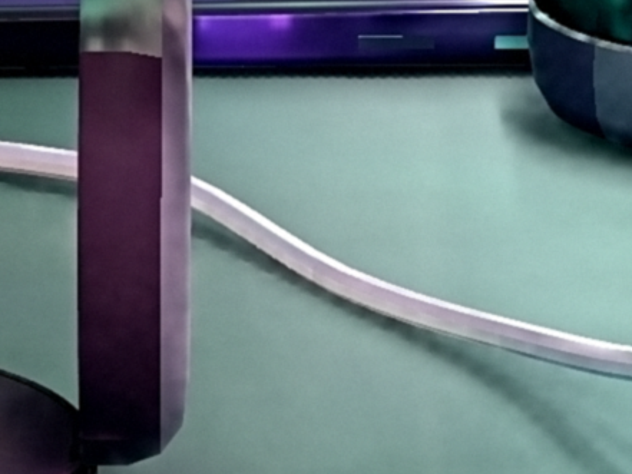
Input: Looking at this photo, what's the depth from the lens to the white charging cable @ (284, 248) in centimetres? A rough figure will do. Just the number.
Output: 58
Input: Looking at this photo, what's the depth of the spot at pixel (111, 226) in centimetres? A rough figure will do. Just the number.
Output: 44
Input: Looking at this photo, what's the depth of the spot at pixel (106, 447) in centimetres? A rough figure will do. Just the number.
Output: 46
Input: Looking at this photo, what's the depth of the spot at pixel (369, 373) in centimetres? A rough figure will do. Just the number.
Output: 55
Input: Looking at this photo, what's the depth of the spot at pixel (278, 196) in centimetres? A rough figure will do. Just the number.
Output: 61
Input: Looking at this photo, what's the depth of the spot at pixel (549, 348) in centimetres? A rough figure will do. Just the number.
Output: 54
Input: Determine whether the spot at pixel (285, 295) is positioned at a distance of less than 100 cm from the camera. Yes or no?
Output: yes
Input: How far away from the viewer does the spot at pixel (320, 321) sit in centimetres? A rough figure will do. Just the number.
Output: 57
